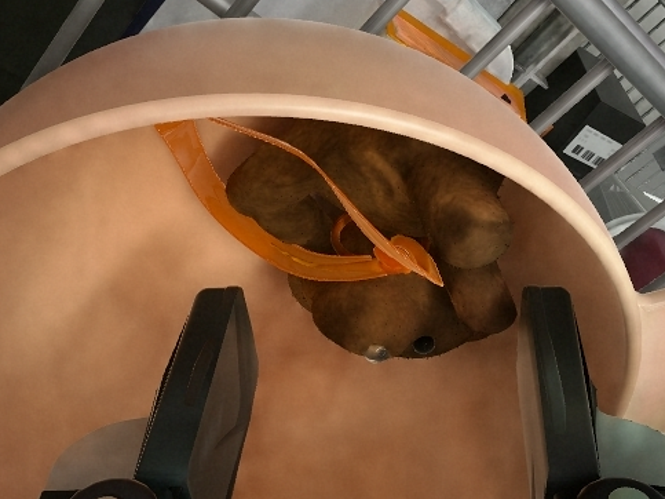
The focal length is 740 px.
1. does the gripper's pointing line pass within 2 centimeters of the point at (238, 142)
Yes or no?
No.
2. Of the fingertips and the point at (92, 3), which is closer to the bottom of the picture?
The fingertips.
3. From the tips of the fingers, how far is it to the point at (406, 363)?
Around 5.0 centimeters.
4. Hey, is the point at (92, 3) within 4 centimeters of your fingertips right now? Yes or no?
No.
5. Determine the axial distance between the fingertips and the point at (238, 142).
Around 3.1 centimeters.
